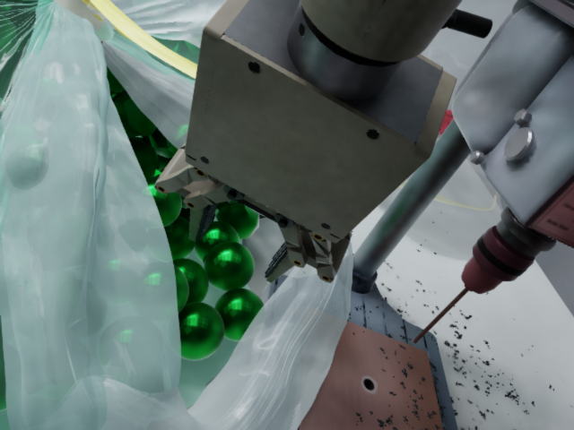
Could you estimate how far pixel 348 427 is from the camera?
0.946ft

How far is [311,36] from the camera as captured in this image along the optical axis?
0.131 meters

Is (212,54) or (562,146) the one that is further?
(562,146)

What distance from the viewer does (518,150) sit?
21.4 cm

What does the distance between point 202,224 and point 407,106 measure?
6.66 inches

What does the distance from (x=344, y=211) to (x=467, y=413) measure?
11.58 inches

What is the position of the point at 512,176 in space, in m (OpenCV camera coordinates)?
(0.108, -0.018, 0.221)

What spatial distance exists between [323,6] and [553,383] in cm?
50.2

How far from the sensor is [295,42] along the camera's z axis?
0.139 metres

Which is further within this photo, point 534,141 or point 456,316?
point 456,316

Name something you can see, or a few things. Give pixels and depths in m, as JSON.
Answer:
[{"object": "green bauble", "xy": [219, 266], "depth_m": 0.335}]

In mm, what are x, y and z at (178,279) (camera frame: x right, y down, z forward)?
(-68, 41, 290)

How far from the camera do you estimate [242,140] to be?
178 mm

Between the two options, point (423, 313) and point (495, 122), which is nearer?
point (495, 122)

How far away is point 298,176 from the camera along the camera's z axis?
0.598ft

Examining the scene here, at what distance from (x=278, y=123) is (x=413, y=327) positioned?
30.3cm

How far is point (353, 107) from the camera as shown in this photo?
0.471 ft

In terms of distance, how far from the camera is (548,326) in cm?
55.9
